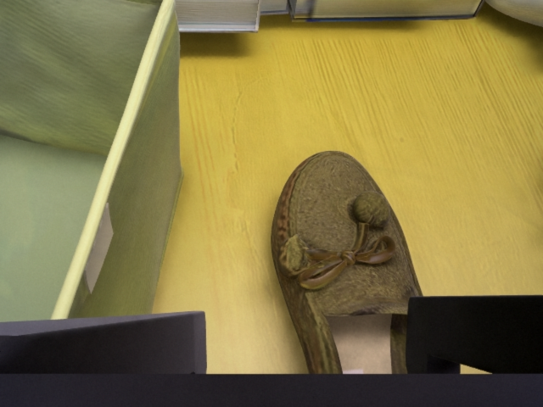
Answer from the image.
Query: In this image, which is closer: point <8, 132> or point <139, 287>?
Result: point <139, 287>
Query: Estimate depth: point <472, 331>.
Result: 7.7 centimeters
Query: Camera-to-point <114, 242> range?
Result: 26.9 centimeters
Query: How far does the camera sit from point <338, 348>?
Result: 34.4 centimeters
Query: please estimate depth for point <383, 345>
Result: 35.0 centimeters
Query: How far away does point <76, 100> sit from the point where this was shot?
Result: 36.1 centimeters
